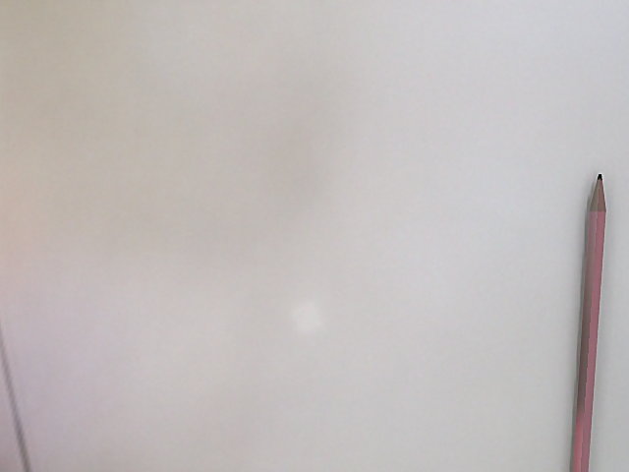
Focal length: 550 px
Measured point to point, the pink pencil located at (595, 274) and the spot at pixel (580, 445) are 4 inches apart.
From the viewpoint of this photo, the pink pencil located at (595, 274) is 10 inches away.
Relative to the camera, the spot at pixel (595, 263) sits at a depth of 10 inches.
